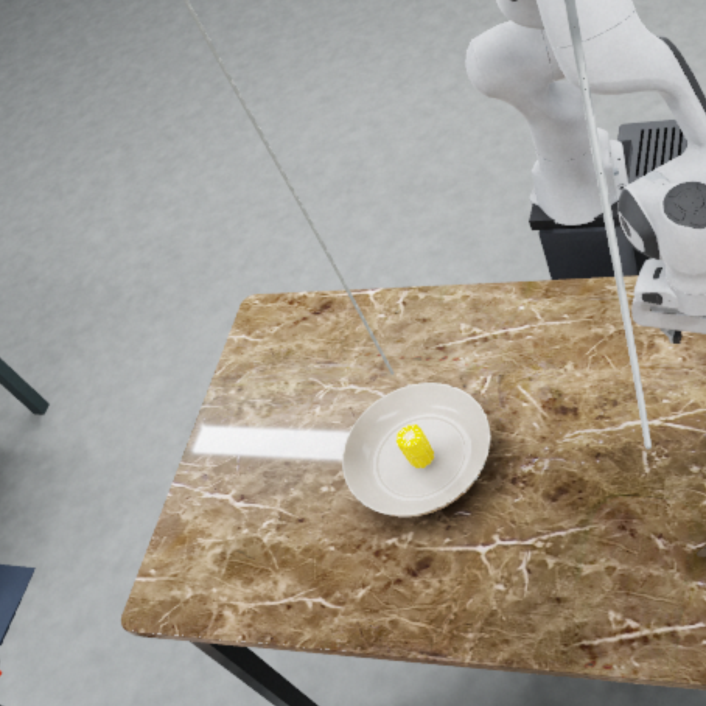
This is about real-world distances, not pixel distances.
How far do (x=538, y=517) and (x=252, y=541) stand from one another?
475mm

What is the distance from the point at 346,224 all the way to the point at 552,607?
1.99m

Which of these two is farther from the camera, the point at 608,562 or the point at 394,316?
the point at 394,316

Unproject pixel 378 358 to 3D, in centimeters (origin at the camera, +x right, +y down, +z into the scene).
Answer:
(4.7, 1.0, 171.0)

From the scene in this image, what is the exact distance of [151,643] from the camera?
94.66 inches

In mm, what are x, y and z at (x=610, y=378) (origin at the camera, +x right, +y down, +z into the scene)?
(418, 42, 1508)

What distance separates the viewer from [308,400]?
1.71m

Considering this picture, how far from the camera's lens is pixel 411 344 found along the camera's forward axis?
1703 mm

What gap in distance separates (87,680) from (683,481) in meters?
1.68

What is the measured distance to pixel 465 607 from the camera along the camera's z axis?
135.9 centimetres

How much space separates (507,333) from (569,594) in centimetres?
50.0

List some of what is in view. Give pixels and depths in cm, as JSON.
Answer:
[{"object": "light gray plate", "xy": [450, 408], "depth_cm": 157.0}]

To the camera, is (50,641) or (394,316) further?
(50,641)

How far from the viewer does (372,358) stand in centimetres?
171.6

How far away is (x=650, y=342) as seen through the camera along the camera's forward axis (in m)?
1.52

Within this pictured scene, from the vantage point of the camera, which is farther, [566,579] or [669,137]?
[669,137]

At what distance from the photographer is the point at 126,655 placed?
2.41 metres

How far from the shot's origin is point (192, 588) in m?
1.55
